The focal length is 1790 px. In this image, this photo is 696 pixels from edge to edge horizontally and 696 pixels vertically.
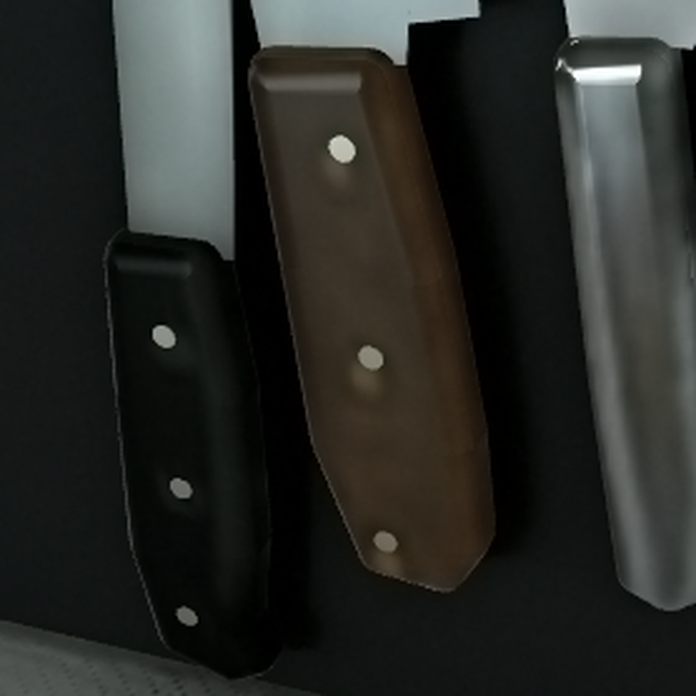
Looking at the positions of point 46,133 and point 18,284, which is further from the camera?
point 18,284

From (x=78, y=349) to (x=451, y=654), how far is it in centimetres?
11.0

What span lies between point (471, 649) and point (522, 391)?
74 mm

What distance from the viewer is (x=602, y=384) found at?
0.33 m

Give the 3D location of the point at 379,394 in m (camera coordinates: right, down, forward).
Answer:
(0.006, 0.009, 0.354)

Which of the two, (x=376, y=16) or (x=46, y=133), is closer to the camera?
(x=376, y=16)

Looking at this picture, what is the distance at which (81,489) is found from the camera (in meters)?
0.43

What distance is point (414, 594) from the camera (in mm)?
407

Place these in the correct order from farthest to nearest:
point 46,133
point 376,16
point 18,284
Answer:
point 18,284 > point 46,133 > point 376,16

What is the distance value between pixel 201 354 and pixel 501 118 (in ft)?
0.26

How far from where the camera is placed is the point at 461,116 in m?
0.34

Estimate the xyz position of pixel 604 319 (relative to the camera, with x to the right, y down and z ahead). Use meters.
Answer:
(0.047, -0.005, 0.326)

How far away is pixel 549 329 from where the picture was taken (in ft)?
1.17

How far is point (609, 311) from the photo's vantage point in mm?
325

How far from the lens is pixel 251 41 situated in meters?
0.35

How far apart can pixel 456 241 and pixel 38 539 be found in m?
0.15

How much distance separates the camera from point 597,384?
1.099ft
